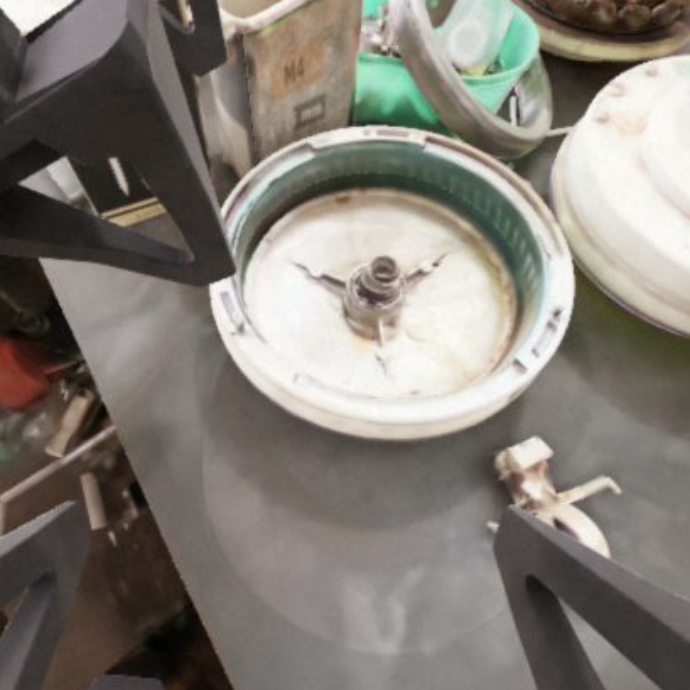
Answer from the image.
<question>Looking at the image, does the spot at pixel (93,336) sit to the right of the end effector?</question>
<answer>nope</answer>
<question>How far left/right must the TCP travel to sit in line with the small dark bearing at (377,270)?</question>
<answer>Probably 2.0 in right.</answer>
<question>Compared with the jaws, is the grey metal ring at (469,108) on the left or the right?</question>
<answer>It's right for the grey metal ring at (469,108).</answer>
<question>Estimate the distance from the fingertips to the spot at pixel (196,199).</question>
<answer>Something like 3.0 in.</answer>
<question>Which direction, up or down in its own view, must the hand go to point right at the grey metal ring at (469,108)?</question>
<answer>Nudge it up.</answer>
<question>Determine how far the end effector tips are from the spot at pixel (522,189).</question>
<answer>I'd put it at 10.0 in.</answer>
<question>Please report the distance between the lens and the grey metal ring at (469,108).</question>
<answer>Close to 11.1 in.</answer>
<question>How far is the small dark bearing at (377,270) in front of your fingers, counting only the gripper's forward direction?</question>
<answer>7.6 in forward.</answer>
